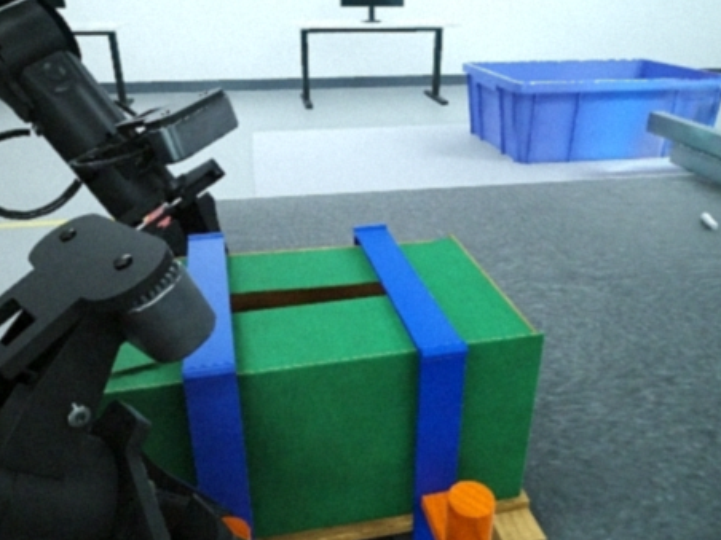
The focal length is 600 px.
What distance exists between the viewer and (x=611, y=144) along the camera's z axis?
4.526 feet

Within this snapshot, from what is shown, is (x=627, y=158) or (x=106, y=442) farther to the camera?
(x=627, y=158)

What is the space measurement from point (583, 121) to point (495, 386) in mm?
1165

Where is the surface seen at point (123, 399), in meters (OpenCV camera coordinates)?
(-0.112, 0.061, 0.286)

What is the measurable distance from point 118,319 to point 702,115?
1.52m

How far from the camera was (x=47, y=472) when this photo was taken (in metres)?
0.17

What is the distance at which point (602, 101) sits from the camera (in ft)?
4.34

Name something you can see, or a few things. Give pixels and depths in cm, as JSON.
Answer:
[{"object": "long grey beam", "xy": [694, 158], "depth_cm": 107.7}, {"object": "blue bracket", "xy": [442, 507], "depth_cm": 33.8}, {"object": "blue crate", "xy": [567, 113], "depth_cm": 132.5}]

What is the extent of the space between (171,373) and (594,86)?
1241mm

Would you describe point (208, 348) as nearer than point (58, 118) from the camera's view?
Yes

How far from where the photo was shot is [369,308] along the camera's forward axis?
34.9cm

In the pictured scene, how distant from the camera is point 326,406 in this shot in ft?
1.02

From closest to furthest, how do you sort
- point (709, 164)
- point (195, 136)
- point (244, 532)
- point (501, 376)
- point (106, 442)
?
point (106, 442) < point (244, 532) < point (501, 376) < point (195, 136) < point (709, 164)

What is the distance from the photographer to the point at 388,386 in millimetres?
315

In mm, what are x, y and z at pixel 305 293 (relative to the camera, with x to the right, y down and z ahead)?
(-40, 17, 441)

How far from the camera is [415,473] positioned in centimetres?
33.9

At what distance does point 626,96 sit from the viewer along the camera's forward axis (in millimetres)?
1327

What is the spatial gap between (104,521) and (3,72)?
1.156ft
